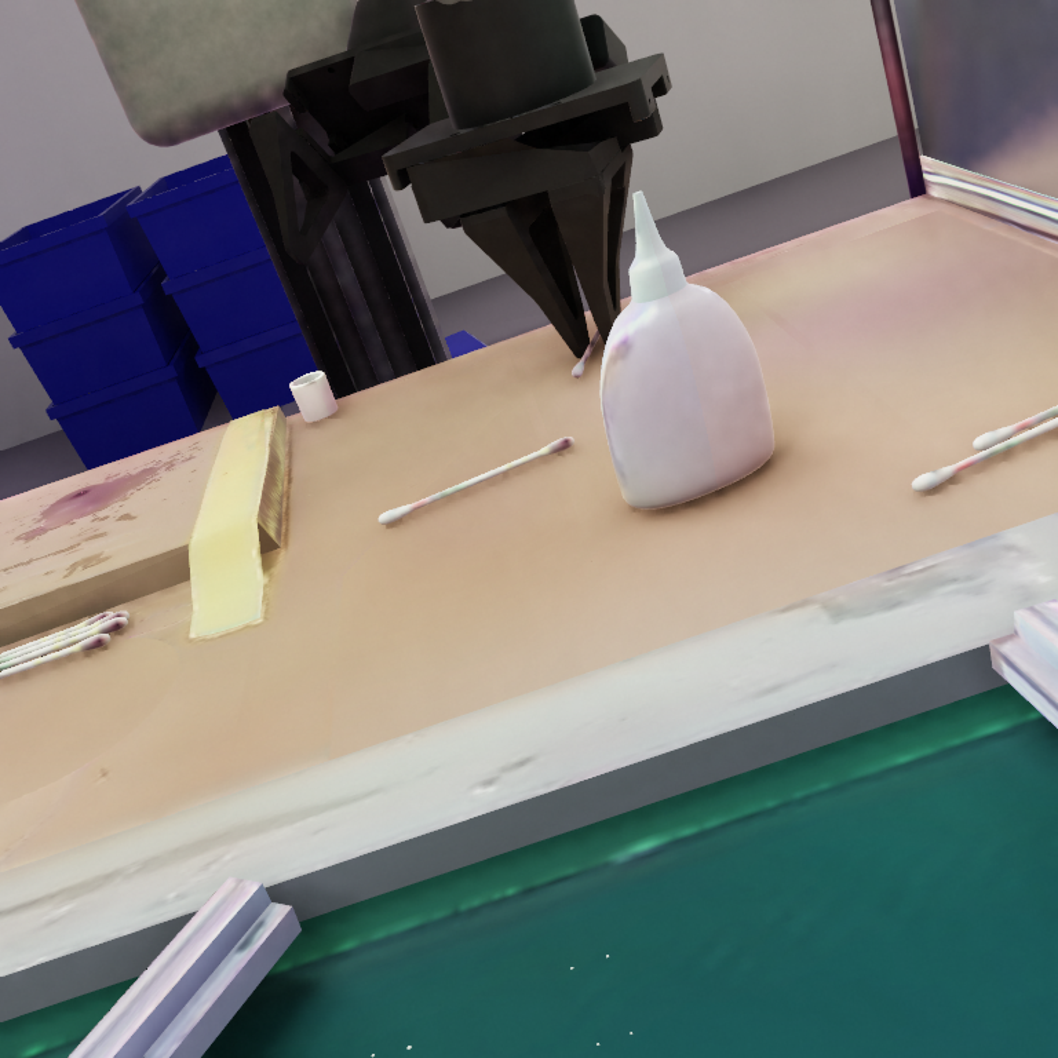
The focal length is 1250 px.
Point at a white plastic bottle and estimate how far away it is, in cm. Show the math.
Pixel: (679, 394)
Endpoints: (655, 300), (708, 493)
Span in the image = sqrt((708 - 655)^2 + (493 - 300)^2) = 200 px
Real span: about 5.8 cm
Distance from the camera = focal length * real span / span in the image = 1250 * 5.8 / 200 = 36.2 cm
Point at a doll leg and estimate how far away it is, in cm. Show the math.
Pixel: (148, 1015)
Endpoints: (154, 959), (227, 1024)
Span in the image = sqrt((227 - 154)^2 + (1024 - 959)^2) = 98 px
Real span: about 1.8 cm
Distance from the camera = focal length * real span / span in the image = 1250 * 1.8 / 98 = 23.0 cm
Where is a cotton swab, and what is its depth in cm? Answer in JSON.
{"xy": [936, 474], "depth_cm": 32.1}
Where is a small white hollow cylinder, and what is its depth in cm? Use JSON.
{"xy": [316, 394], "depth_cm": 54.7}
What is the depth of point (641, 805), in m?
0.265
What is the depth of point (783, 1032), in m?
0.203
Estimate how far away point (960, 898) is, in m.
0.216
